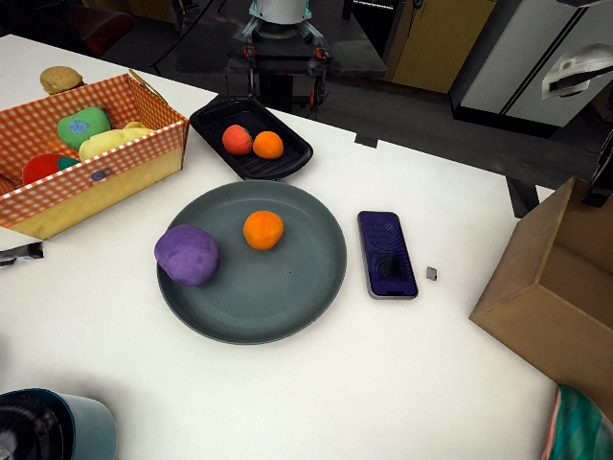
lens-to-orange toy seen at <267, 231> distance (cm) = 35
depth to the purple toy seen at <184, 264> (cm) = 30
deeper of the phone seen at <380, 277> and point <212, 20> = point <212, 20>
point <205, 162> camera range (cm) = 49
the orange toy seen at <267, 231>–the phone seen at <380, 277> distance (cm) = 17
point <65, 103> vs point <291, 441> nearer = point <291, 441>
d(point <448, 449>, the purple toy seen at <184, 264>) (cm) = 35
